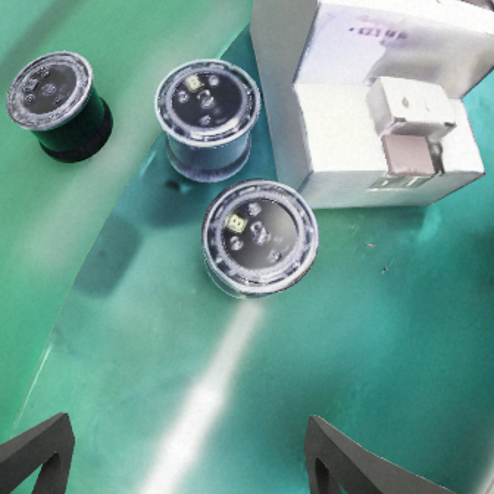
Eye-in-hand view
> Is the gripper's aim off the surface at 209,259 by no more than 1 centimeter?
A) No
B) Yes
A
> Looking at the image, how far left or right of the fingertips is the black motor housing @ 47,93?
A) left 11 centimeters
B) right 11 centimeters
A
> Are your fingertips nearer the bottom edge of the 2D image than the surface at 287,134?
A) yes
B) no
A
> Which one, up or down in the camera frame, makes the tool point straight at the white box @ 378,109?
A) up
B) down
A
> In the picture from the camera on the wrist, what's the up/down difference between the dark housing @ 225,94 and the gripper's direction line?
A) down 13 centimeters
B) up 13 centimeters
B
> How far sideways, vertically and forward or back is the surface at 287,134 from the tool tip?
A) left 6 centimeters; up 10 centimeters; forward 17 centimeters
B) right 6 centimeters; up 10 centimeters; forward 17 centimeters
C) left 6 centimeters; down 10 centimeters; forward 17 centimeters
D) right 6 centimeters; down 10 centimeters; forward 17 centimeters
B
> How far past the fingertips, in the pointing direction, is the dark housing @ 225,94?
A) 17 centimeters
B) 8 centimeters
A
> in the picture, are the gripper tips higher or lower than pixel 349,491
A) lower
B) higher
B
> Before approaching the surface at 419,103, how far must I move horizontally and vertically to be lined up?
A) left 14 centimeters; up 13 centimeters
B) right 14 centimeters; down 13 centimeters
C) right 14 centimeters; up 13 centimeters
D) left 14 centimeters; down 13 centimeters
C
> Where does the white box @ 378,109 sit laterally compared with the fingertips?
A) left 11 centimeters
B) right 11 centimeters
B
